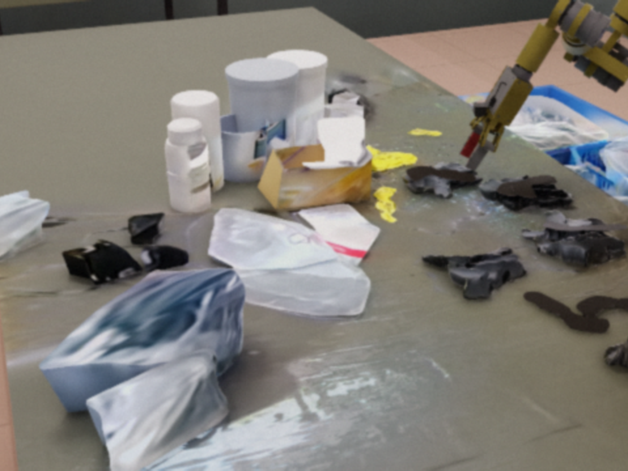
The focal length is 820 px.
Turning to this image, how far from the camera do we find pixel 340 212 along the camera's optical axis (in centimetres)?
164.0

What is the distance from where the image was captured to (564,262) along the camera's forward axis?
4.894 ft

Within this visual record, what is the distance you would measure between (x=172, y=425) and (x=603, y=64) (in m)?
1.273

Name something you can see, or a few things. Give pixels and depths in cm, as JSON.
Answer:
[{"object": "small white bottle", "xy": [185, 152], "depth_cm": 155.7}, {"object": "translucent plastic bag", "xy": [314, 281], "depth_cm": 141.0}]

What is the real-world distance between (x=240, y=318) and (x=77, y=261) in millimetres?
356

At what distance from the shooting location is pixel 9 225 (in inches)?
57.84

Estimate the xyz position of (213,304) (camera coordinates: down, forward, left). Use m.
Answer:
(0.098, 1.164, 0.142)

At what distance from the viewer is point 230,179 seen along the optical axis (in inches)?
69.05

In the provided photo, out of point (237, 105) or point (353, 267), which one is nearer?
point (353, 267)

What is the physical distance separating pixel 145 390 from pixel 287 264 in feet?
1.465

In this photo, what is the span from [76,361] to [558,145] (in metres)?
1.803

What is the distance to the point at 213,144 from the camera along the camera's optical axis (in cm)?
165.8

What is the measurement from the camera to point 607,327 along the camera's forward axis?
51.50 inches

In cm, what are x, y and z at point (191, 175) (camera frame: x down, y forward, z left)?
(-11.5, 158.1, 23.6)

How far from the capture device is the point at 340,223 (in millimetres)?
1600

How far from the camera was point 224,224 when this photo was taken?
1.537 meters

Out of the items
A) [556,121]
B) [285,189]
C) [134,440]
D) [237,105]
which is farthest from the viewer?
[556,121]

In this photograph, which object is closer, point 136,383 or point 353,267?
point 136,383
